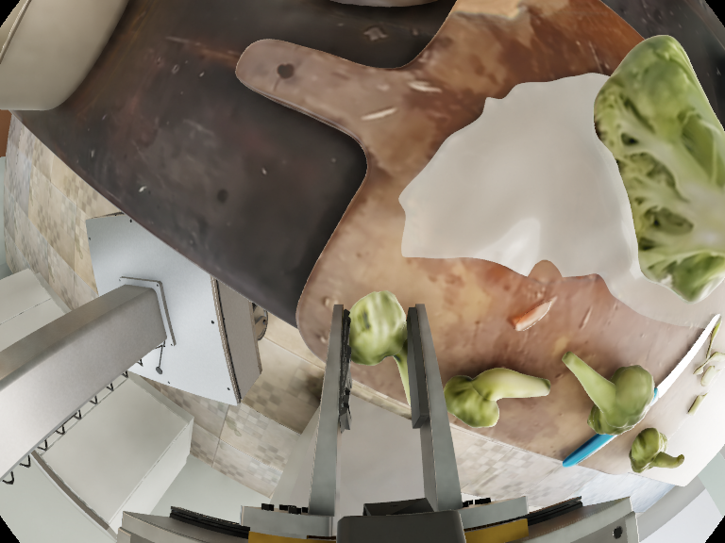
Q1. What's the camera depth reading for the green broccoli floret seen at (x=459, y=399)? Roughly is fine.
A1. 14 cm

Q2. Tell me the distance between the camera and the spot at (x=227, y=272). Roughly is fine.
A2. 19 cm

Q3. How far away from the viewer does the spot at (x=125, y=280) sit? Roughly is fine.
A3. 64 cm

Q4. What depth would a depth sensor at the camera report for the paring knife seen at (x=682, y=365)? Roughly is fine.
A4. 13 cm

